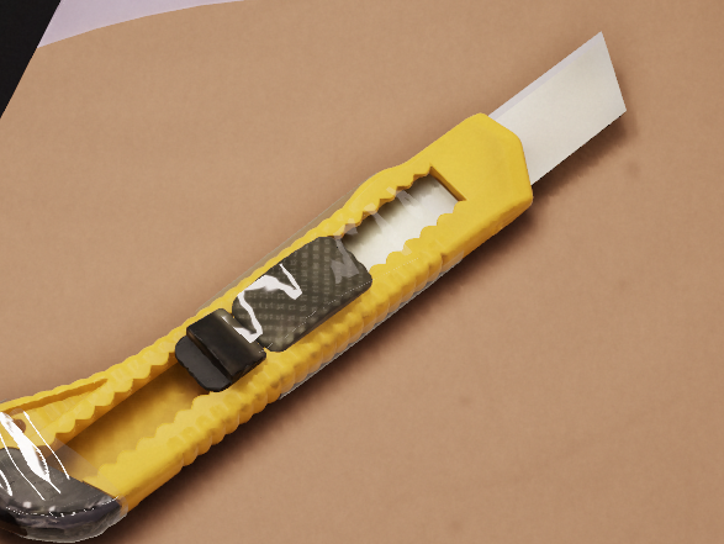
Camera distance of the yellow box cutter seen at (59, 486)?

Around 0.575 m

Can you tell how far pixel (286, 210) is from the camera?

Around 0.624 m

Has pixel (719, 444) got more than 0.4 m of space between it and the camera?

Yep

